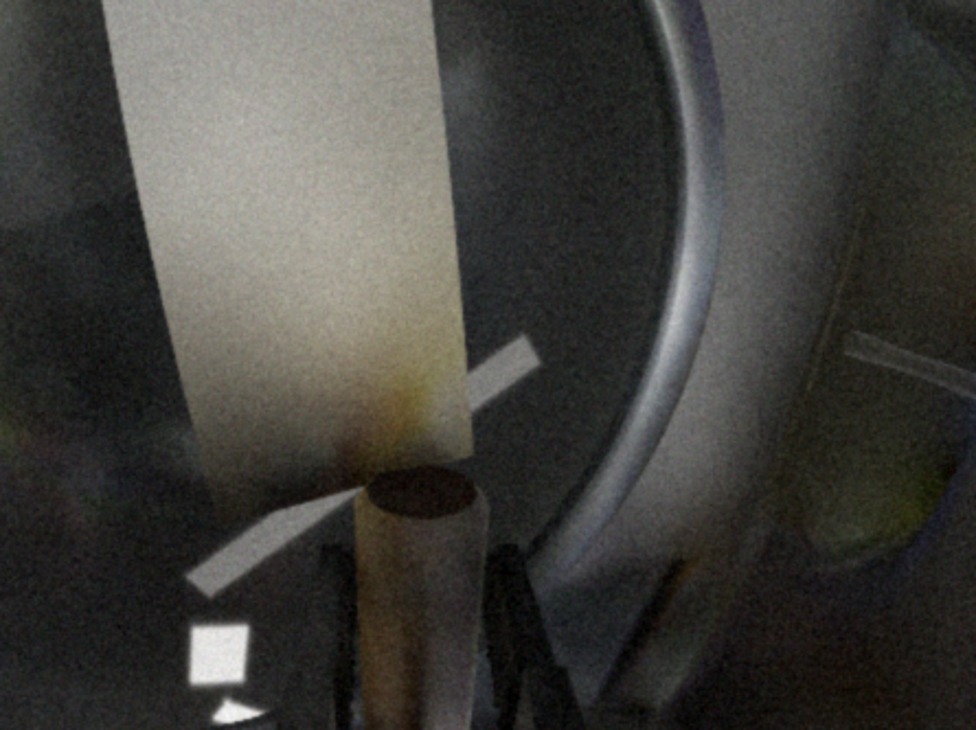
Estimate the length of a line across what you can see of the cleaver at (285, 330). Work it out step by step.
Physical size ≈ 5.5 cm
Opposite edges: (173, 345), (462, 307)
Size in pixels = sqrt((462 - 173)^2 + (345 - 307)^2) = 291 px
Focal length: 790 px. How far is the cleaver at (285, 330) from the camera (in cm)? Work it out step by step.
Depth = focal length * physical size / size in pixels = 790 * 5.5 / 291 = 14.9 cm
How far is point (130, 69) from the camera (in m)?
0.109
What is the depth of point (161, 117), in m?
0.115
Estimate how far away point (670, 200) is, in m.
0.184
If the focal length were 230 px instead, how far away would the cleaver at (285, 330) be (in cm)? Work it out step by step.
Depth = focal length * physical size / size in pixels = 230 * 5.5 / 291 = 4.3 cm
